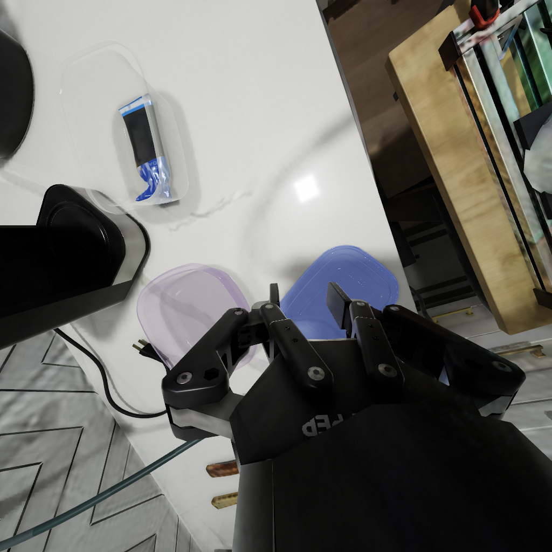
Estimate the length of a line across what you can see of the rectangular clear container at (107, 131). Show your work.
Physical span ≈ 12.0 cm
Endpoints: (69, 144), (172, 110)
Span in the image = √((172 - 69)² + (144 - 110)²) = 108 px
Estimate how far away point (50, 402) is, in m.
0.37
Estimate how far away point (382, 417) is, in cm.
3.7
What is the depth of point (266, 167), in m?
0.25
